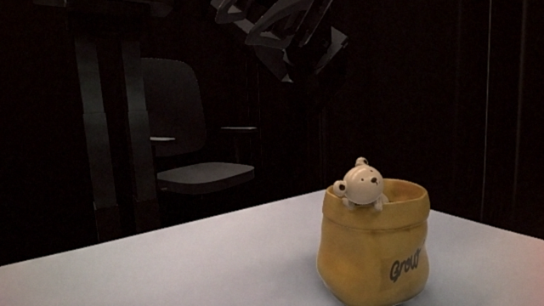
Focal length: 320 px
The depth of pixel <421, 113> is 150 cm.
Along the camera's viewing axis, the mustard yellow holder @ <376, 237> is 21 cm out.
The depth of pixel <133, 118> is 78 cm.
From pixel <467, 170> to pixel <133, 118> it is 130 cm.
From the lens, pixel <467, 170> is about 134 cm away.
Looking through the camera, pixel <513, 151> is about 121 cm away.
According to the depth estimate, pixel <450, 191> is 141 cm from the camera.
